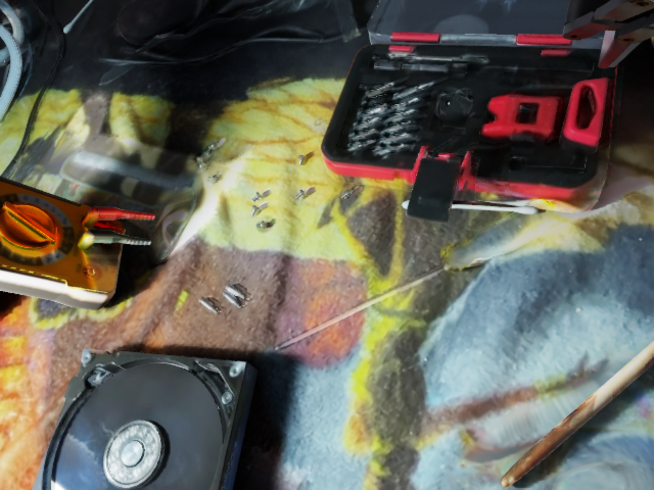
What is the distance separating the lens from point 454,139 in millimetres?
301

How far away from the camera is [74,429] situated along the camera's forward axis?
10.91 inches

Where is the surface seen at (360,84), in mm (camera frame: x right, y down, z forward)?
(22, -107, 343)

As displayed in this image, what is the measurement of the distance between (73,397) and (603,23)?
306mm

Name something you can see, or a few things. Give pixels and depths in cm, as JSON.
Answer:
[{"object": "white power cord", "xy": [12, 47], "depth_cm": 46.1}, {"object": "white cotton swab", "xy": [461, 206], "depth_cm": 30.0}, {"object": "thin brown rod", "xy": [646, 359], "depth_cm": 23.4}, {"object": "black cable", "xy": [59, 53], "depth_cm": 47.8}, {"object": "red notched block", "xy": [530, 114], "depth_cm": 29.4}, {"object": "multimeter", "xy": [53, 234], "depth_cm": 29.9}]

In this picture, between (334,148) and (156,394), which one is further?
(334,148)

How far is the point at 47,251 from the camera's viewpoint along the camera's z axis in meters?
0.295

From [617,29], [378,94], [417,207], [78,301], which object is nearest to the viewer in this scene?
[617,29]

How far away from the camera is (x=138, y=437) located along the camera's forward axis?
26.4 centimetres

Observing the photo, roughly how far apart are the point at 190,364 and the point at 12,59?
36.1cm

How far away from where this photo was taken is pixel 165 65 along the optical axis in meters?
0.428

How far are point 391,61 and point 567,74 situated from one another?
0.108 meters

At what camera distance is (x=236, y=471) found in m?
0.258

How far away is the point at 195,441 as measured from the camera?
10.18 inches

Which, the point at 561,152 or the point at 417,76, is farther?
the point at 417,76

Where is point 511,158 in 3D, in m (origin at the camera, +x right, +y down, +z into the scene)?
(0.104, -0.049, 0.290)

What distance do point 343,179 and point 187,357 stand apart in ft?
0.468

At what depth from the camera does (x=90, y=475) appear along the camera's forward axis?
0.861ft
